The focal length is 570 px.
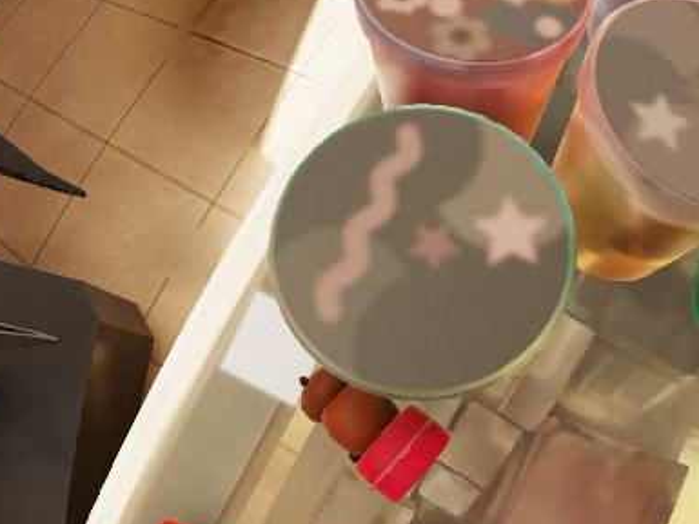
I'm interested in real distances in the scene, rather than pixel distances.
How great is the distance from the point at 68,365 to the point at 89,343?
0.060 m

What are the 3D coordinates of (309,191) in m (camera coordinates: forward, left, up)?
(0.092, 0.007, 0.012)

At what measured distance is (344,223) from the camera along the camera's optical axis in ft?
0.295

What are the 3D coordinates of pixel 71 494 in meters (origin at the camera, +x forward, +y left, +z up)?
(0.849, 0.486, -0.397)

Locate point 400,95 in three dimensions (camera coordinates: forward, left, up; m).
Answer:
(0.120, -0.011, 0.037)

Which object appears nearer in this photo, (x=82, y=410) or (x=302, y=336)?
(x=302, y=336)

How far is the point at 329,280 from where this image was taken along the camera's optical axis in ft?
0.289

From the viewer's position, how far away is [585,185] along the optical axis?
0.111 m

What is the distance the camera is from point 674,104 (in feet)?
0.287

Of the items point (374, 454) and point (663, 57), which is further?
point (374, 454)

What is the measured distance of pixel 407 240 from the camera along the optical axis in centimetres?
8.8

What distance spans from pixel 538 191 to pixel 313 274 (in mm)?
38

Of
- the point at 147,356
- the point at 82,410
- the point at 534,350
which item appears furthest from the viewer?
the point at 147,356

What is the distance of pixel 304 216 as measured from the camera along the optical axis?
9.1cm

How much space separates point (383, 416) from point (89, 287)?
94.7cm

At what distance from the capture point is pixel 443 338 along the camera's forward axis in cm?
8.3

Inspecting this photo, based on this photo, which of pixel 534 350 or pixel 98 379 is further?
pixel 98 379

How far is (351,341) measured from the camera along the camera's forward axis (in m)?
0.085

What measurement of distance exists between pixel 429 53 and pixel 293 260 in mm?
44

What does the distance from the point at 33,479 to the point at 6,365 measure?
213 mm

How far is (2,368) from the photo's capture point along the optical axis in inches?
36.05

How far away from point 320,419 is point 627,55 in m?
0.107

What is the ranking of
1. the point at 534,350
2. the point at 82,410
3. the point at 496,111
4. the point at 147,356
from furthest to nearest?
the point at 147,356, the point at 82,410, the point at 496,111, the point at 534,350
